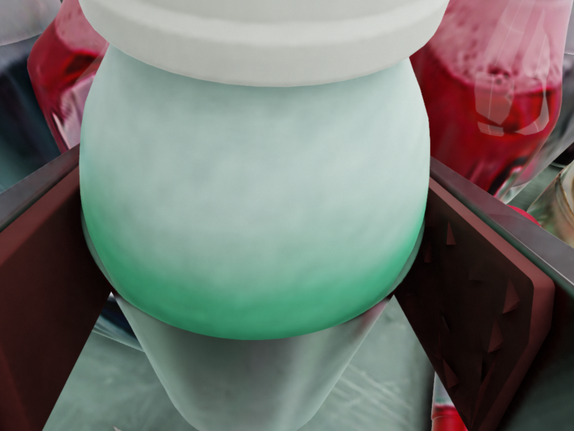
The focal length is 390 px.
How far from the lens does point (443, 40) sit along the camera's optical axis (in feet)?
0.40

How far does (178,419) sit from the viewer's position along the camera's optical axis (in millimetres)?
150

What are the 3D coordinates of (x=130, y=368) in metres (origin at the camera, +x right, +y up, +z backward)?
(-0.065, -0.063, -0.159)

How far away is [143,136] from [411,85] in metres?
0.03

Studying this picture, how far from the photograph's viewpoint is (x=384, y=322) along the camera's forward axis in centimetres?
18.4

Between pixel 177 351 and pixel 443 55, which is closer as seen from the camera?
pixel 177 351

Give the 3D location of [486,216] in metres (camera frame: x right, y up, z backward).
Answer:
(0.023, 0.000, -0.048)

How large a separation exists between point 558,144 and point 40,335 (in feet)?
0.68

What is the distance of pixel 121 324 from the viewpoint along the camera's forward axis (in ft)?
0.46

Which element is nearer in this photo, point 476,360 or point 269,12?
point 269,12

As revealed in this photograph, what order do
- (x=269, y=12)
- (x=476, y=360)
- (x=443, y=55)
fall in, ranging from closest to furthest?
1. (x=269, y=12)
2. (x=476, y=360)
3. (x=443, y=55)

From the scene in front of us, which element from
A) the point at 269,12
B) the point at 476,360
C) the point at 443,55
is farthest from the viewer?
the point at 443,55

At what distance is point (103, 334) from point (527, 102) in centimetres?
16.2

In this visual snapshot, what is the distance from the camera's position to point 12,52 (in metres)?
0.12

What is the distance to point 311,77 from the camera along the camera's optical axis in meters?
0.03

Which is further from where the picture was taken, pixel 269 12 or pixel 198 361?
pixel 198 361

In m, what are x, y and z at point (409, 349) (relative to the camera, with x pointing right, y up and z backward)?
(0.053, -0.059, -0.177)

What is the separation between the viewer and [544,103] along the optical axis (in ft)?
0.38

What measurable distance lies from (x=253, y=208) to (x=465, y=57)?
0.358 feet

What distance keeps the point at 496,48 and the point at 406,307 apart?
0.286 ft

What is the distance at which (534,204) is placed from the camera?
22.4 centimetres

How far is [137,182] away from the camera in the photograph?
3.3cm
